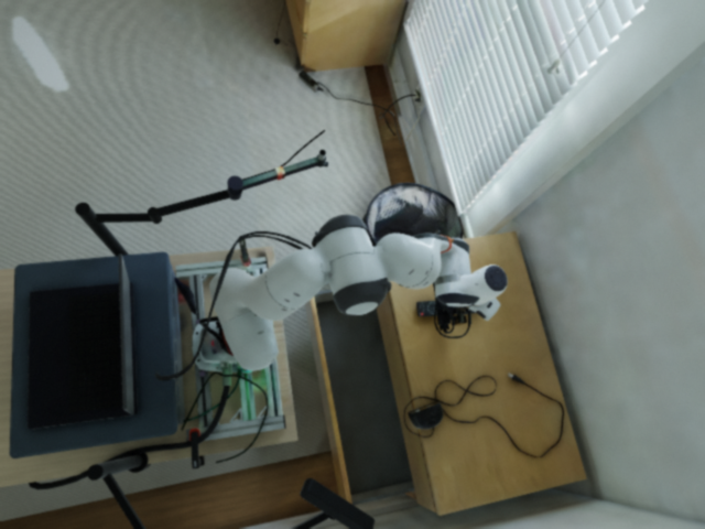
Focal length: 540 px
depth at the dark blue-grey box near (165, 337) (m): 1.5
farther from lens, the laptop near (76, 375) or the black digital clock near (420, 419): black digital clock
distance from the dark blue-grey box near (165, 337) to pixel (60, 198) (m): 1.3
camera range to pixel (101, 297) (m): 1.4
